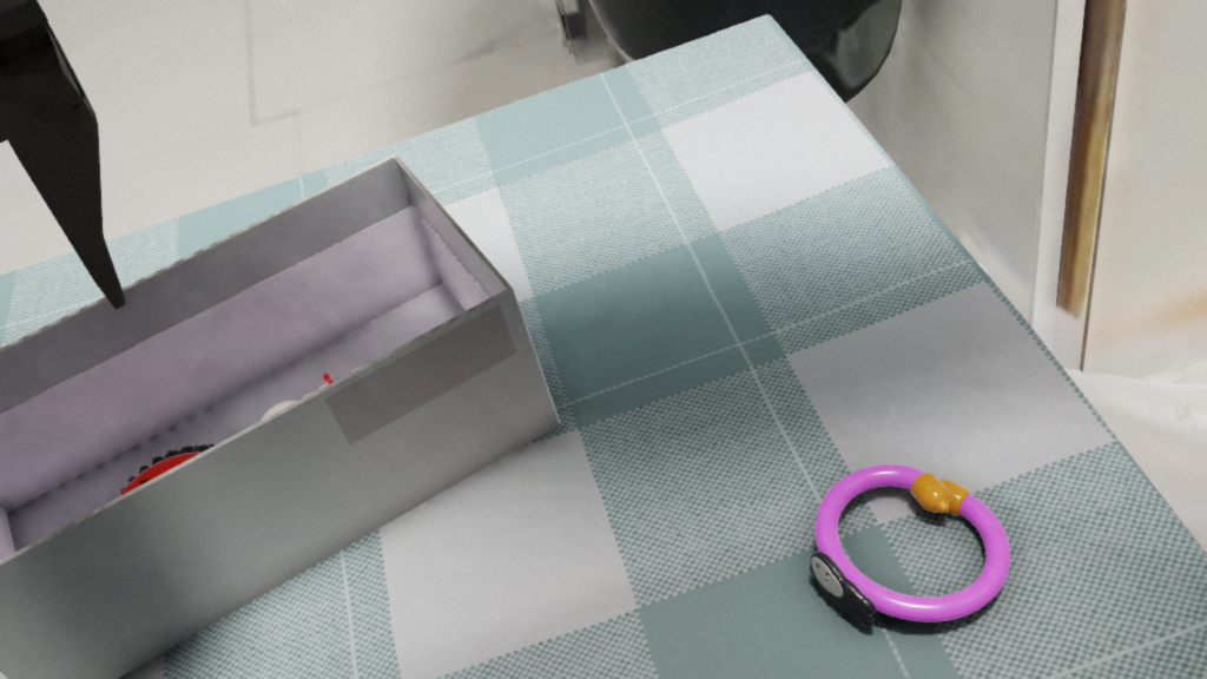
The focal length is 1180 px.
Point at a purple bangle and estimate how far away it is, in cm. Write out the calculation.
Pixel: (851, 594)
Opposite edges: (817, 545), (1008, 545)
Apparent size = 1008 − 817 = 191 px
Real size ≈ 5.3 cm
Distance from the camera = focal length × real size ÷ apparent size = 1180 × 5.3 ÷ 191 = 32.7 cm
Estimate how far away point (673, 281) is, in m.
0.452
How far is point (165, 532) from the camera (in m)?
0.350
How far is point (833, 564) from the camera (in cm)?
32.9
